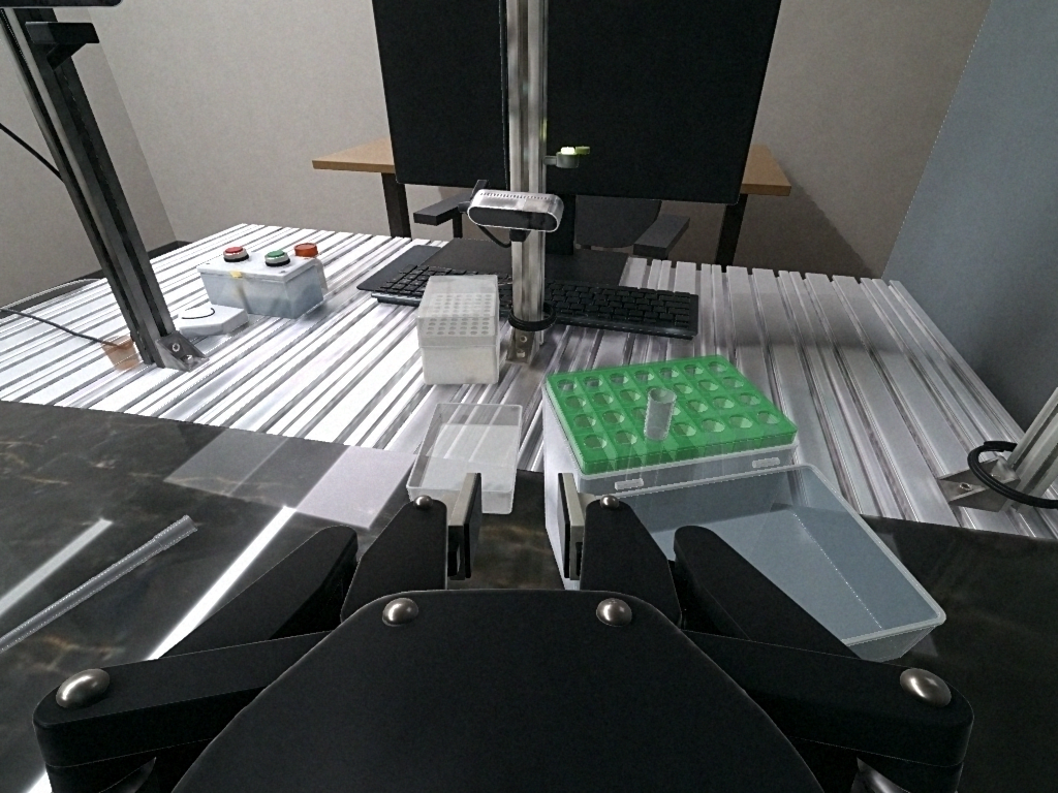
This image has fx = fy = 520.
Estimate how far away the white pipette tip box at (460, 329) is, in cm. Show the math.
Physical size ≈ 8.9 cm
Edge pixels: (417, 330), (500, 329)
Size in pixels = √((500 − 417)² + (330 − 329)²) = 83 px
Depth = focal length × physical size ÷ size in pixels = 520 × 8.9 ÷ 83 = 55.8 cm
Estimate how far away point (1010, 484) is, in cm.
39.4
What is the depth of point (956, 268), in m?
0.67
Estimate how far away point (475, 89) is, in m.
0.75
